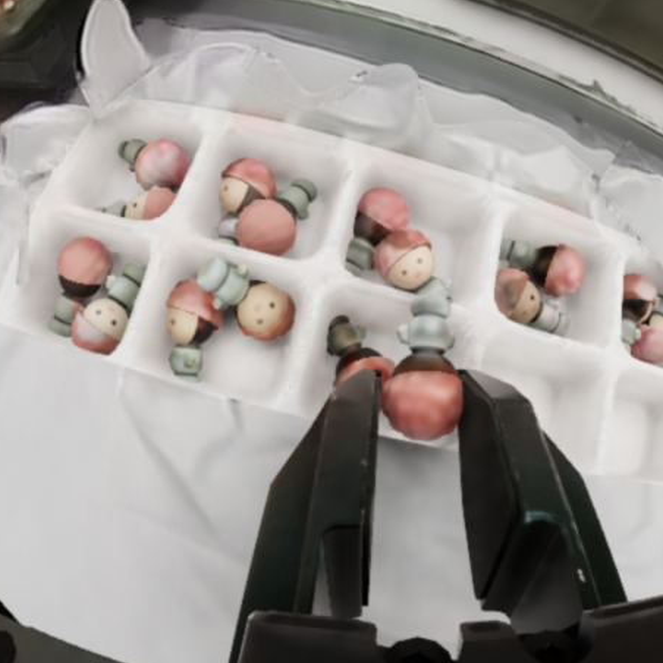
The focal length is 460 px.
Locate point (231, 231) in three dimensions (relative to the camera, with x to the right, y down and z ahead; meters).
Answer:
(-0.032, -0.031, 0.139)

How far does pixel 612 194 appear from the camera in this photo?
128mm

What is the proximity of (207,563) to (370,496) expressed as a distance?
2.68 inches

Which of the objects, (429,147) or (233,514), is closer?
(233,514)

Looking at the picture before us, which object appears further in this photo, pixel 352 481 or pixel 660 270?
pixel 660 270

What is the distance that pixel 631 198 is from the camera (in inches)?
4.98

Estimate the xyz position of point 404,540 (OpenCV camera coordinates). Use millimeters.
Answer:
(18, 53, 108)

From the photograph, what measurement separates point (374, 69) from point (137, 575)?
6.03 inches

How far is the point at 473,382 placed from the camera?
0.299 ft

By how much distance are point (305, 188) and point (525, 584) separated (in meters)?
0.129

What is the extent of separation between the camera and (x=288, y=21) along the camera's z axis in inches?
6.89

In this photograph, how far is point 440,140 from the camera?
12.8 centimetres

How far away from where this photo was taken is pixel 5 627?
0.105ft

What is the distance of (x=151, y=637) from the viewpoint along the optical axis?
0.324 feet

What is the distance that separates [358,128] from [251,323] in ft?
0.215

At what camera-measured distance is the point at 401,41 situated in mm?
176

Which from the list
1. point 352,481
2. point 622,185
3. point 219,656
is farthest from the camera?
point 622,185
